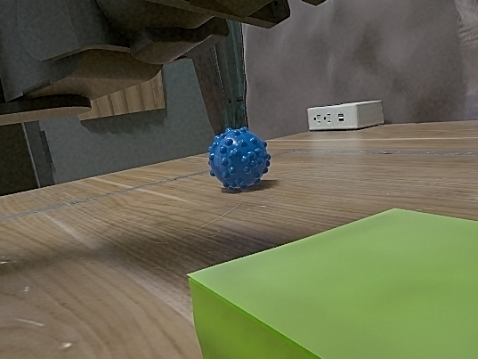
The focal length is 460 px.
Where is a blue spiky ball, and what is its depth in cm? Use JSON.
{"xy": [249, 160], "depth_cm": 43.2}
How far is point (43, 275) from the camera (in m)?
0.28
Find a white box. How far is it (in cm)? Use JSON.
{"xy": [336, 120], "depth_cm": 87.9}
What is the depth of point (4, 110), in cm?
27.8
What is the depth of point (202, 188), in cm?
49.2
